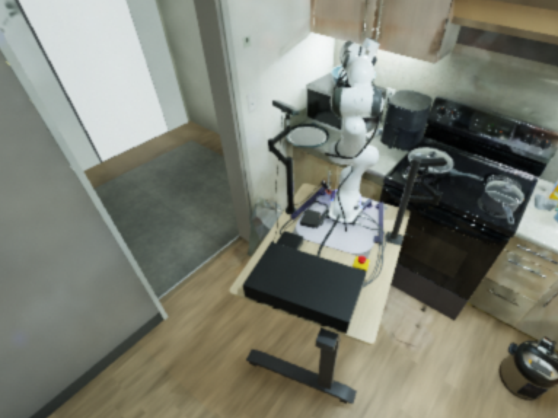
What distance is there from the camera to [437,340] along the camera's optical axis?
80.34 inches

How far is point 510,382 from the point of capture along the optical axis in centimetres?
173.1

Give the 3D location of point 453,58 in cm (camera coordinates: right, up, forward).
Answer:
(107.7, 89.7, 196.2)

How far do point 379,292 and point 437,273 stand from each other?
0.799 meters

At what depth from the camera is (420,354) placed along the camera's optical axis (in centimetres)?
197.8

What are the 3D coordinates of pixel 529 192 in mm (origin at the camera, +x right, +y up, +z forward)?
(1449, 82, 1736)

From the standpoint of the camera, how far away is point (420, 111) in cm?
201.9

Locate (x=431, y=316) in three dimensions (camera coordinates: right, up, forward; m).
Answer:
(1.104, -0.788, 2.172)

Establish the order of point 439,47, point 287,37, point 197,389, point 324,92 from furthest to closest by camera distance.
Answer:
point 324,92, point 287,37, point 197,389, point 439,47

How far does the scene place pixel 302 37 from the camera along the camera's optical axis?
2.196 meters

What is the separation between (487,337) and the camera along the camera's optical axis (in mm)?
2025

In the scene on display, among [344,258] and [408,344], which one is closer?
[344,258]

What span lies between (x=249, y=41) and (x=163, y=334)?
74.27 inches

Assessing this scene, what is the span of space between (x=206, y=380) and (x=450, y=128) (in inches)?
86.79

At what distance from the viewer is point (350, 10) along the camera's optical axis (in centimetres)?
197.2

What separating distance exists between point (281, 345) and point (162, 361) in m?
0.753

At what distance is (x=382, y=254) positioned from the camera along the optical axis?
1.569m

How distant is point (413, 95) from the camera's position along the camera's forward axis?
2.163 metres

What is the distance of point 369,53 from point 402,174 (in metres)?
0.704

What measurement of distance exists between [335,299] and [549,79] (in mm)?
1673

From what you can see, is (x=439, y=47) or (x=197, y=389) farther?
(x=197, y=389)

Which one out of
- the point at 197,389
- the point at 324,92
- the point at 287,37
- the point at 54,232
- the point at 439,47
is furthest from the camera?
the point at 324,92
